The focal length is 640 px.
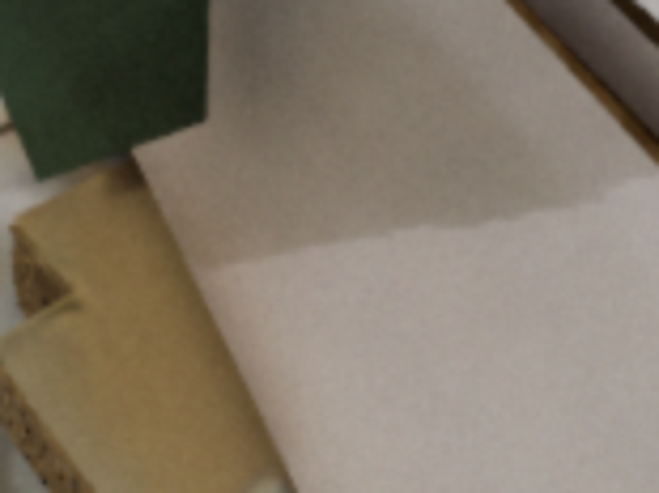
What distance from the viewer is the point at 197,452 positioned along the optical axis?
128 millimetres

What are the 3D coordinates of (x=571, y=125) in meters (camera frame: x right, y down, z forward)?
(0.019, -0.010, 0.051)

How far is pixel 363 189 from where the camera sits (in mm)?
77

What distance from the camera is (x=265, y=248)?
0.345 ft

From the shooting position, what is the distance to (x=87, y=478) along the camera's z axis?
12.0 cm

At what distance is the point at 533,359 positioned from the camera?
0.063 meters

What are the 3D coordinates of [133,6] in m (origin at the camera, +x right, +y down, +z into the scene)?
(-0.020, -0.025, 0.063)

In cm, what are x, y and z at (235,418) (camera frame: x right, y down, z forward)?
(-2.0, 3.3, 13.4)

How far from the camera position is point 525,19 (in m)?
0.051

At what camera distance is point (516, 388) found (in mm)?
66

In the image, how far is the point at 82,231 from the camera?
0.143m

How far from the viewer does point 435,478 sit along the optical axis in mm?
84
